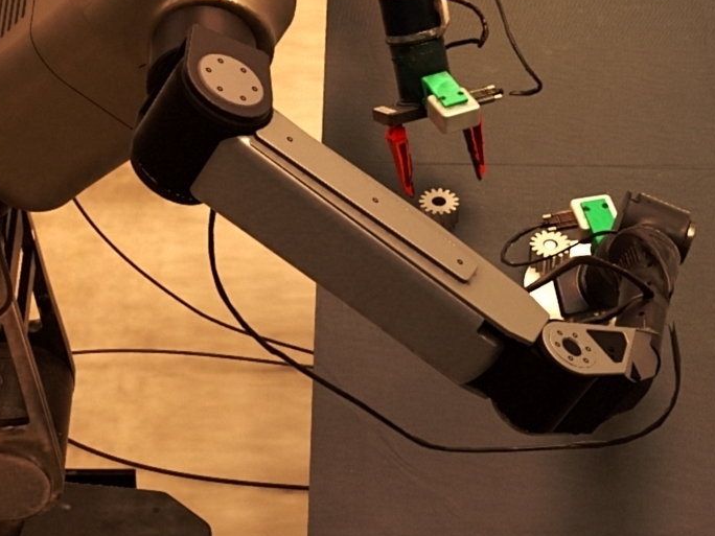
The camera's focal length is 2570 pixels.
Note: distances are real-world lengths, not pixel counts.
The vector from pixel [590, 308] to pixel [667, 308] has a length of 0.25 meters.
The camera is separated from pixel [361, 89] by 2.87 meters.
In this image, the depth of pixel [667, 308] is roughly 2.24 meters.
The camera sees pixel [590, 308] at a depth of 2.48 meters.
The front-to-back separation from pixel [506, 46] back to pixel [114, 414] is 0.81 meters.
